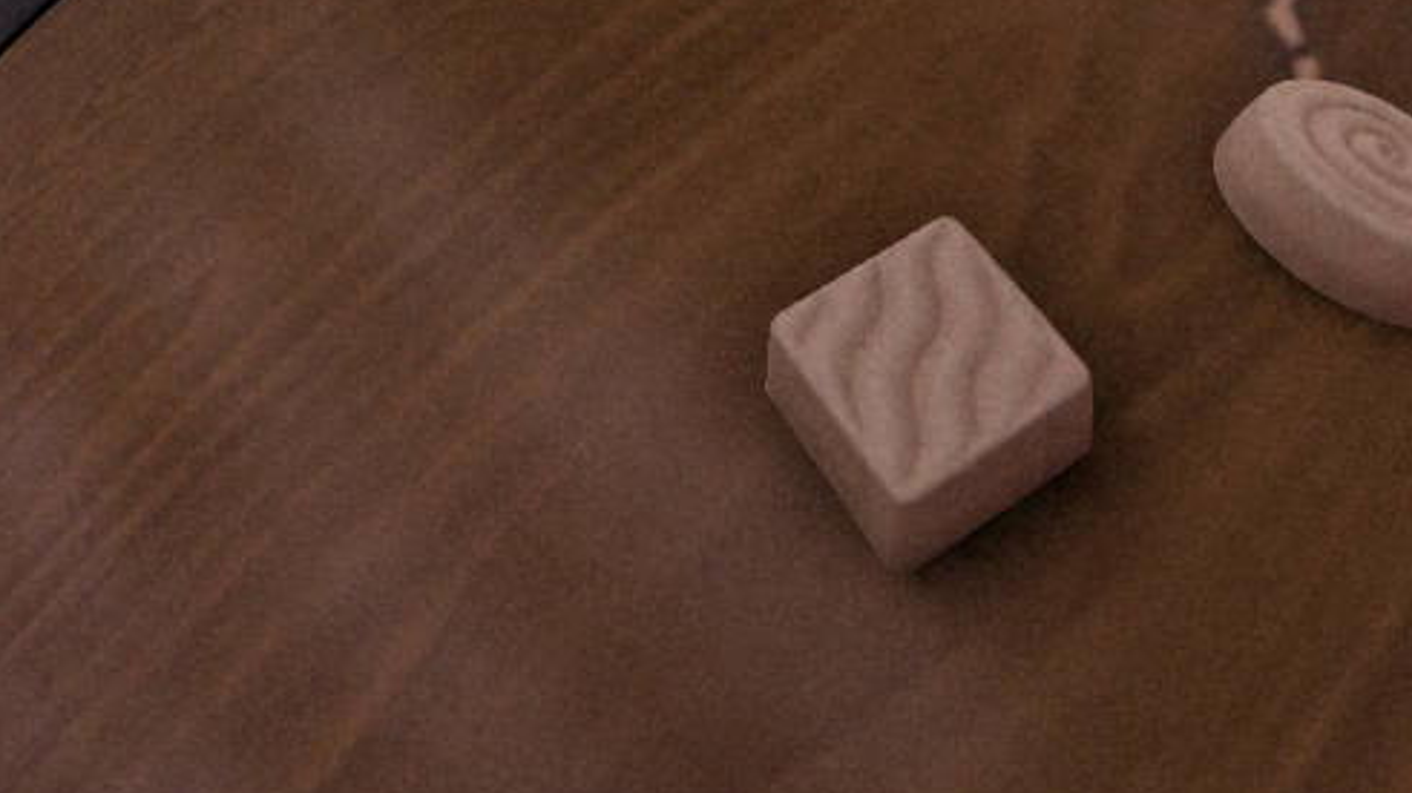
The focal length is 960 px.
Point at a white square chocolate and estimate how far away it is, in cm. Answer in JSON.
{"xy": [864, 366], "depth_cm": 9.1}
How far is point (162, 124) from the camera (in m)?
0.161
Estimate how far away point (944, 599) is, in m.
0.098
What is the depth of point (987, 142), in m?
0.117
